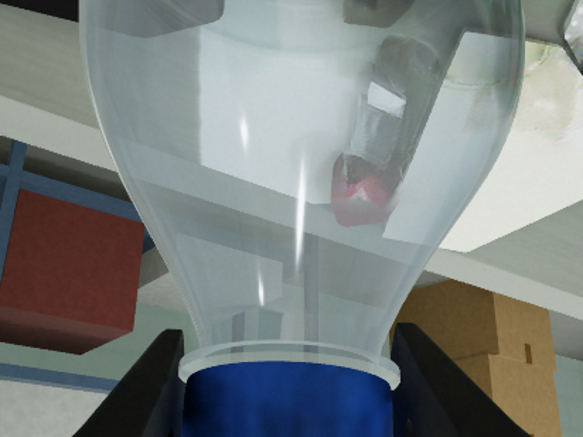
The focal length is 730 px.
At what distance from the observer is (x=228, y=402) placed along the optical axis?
0.096 metres

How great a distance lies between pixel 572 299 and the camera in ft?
3.109

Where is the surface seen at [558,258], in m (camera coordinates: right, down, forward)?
(0.300, 0.044, 0.814)

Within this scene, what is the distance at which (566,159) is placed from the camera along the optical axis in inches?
22.90

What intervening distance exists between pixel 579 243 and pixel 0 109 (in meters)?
0.585

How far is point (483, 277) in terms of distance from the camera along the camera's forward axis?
878mm

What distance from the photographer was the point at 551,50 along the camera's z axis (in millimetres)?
465

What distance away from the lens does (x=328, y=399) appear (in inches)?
3.73

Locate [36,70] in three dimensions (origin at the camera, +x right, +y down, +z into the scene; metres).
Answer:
(-0.177, -0.103, 0.503)

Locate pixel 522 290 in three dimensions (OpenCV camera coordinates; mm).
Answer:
(293, 91, 919)

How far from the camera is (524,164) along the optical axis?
0.584 meters

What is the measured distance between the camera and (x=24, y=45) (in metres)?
0.478

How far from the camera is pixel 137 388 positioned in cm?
9.2
